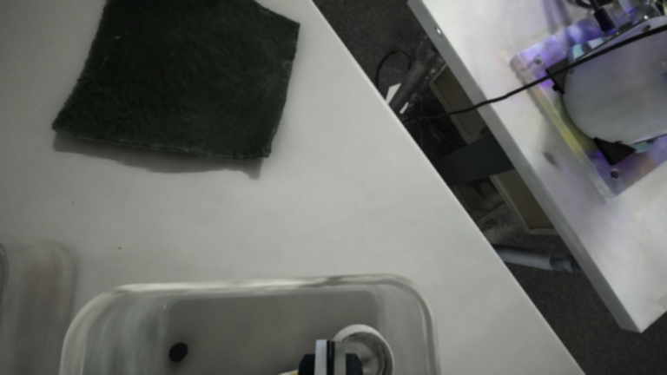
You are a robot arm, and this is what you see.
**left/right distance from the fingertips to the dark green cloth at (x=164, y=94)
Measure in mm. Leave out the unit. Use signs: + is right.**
-114

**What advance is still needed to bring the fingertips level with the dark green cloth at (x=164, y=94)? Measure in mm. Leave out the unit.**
89

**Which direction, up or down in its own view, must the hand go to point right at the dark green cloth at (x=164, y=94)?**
up

